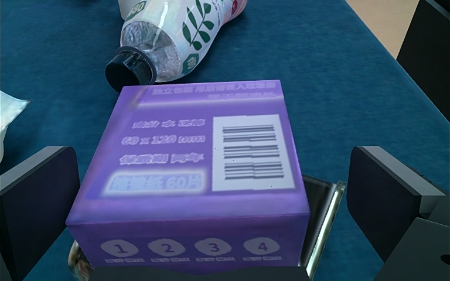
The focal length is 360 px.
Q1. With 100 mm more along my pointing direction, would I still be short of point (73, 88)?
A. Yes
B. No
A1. A.

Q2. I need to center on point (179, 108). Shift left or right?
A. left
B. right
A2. A.

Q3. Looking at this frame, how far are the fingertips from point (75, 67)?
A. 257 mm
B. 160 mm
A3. A.

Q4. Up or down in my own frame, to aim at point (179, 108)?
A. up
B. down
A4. A.

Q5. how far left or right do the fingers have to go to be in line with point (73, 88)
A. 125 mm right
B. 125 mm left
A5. B.

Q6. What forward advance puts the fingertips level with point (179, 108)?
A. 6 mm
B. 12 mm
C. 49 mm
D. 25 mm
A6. D.

